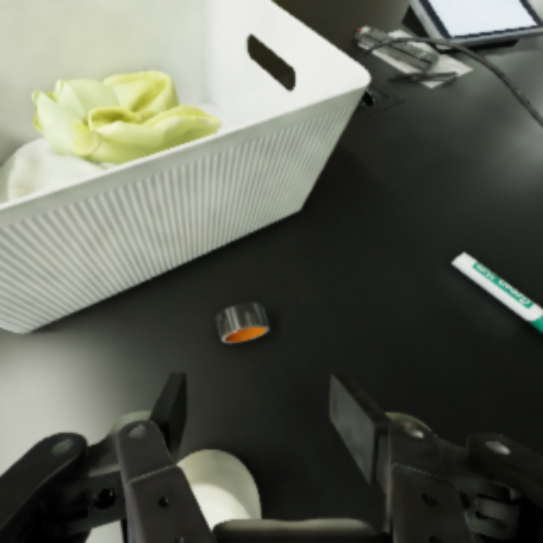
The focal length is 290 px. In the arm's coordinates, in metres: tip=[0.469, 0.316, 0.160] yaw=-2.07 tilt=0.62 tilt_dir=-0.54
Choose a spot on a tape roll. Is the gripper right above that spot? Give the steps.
Tape roll: pixel (236, 321)
Spot straight below the gripper: (238, 410)
Offset right in the picture: about -0.003 m
Offset up in the picture: about 0.067 m
Picture right, in the arm's axes = (cos(yaw), sin(yaw)) = (cos(-2.07), sin(-2.07)) = (-0.479, -0.878)
Picture up, in the arm's axes = (-sin(yaw), cos(yaw)) = (0.878, -0.479)
Move = offset right * picture right + offset up * picture up = -0.003 * (-0.479, -0.878) + 0.067 * (0.878, -0.479) = (0.060, -0.029) m
Target = tip + move = (0.469, 0.316) + (0.060, -0.029) = (0.529, 0.287) m
Distance to move = sqrt(0.060^2 + (-0.029)^2) = 0.067 m
Lined up (within 0.02 m)? 0.067 >= 0.02, so no
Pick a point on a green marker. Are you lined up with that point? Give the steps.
Green marker: pixel (475, 275)
Spot straight below the gripper: (238, 410)
Offset right in the picture: about 0.268 m
Offset up in the picture: about 0.136 m
Picture right, in the arm's axes = (cos(yaw), sin(yaw)) = (cos(-2.07), sin(-2.07)) = (-0.479, -0.878)
Picture up, in the arm's axes = (-sin(yaw), cos(yaw)) = (0.878, -0.479)
Move = offset right * picture right + offset up * picture up = 0.268 * (-0.479, -0.878) + 0.136 * (0.878, -0.479) = (-0.009, -0.300) m
Target = tip + move = (0.469, 0.316) + (-0.009, -0.300) = (0.460, 0.016) m
Distance to move = sqrt((-0.009)^2 + (-0.300)^2) = 0.300 m
Lined up (within 0.02 m)? 0.300 >= 0.02, so no
